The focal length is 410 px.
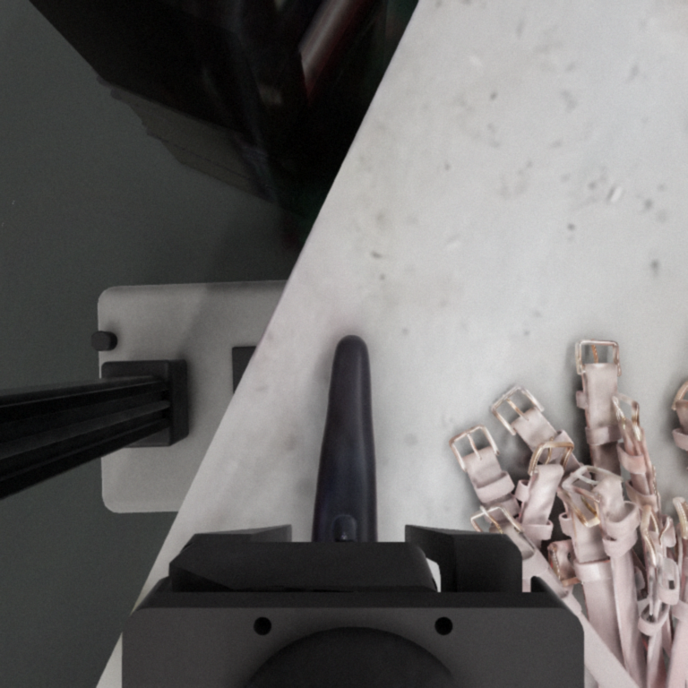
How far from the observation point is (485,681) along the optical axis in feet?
0.293

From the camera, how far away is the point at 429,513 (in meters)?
0.268

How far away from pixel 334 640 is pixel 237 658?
2.3 centimetres

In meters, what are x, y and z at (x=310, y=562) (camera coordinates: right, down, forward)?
(-0.009, 0.059, 0.110)

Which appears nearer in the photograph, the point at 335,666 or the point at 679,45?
the point at 335,666

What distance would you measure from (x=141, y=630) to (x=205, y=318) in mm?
774

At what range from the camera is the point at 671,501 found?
26.6 centimetres

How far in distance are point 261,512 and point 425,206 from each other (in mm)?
231

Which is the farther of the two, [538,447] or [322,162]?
[322,162]

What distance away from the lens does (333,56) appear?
0.731 meters

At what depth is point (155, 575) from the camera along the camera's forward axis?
0.883 ft

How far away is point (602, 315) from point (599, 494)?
0.378 ft

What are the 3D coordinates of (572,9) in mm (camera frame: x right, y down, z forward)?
(154, -225, 272)

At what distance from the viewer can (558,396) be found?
0.879 ft

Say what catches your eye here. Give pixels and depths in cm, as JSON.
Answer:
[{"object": "pink buckle strap", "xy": [623, 532], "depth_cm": 21.9}]

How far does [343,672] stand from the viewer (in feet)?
0.253

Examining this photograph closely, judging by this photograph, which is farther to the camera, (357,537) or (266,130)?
(266,130)

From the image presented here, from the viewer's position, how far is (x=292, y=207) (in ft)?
3.208
